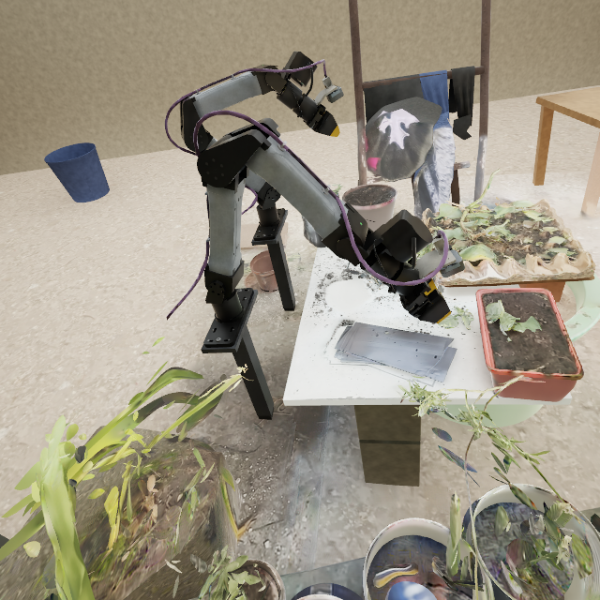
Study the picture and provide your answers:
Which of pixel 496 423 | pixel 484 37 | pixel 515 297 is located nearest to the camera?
pixel 515 297

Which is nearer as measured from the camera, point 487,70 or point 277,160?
point 277,160

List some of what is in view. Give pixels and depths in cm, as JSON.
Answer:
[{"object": "green cutting", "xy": [532, 324], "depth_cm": 64.3}, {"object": "cardboard egg trays", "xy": [526, 247], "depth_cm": 84.8}]

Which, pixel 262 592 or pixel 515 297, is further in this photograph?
pixel 515 297

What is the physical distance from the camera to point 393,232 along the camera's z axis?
0.648 metres

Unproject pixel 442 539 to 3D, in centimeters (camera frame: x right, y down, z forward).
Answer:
(21.3, 35.9, 58.1)

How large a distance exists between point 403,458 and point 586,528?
1.232 ft

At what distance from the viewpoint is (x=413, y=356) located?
0.738m

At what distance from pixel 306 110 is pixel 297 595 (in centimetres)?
109.3

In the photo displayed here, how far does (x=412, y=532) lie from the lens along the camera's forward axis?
59.6cm

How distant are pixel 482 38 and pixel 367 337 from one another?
1087 millimetres

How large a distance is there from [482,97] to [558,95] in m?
0.698

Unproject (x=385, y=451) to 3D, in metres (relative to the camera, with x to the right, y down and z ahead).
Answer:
(0.190, 0.336, 0.861)

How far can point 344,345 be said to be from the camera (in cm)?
79.3

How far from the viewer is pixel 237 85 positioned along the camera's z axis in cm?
100.2

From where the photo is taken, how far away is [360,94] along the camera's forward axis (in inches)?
47.54

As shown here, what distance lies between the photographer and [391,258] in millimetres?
689

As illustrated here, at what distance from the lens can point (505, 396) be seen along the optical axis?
0.636 metres
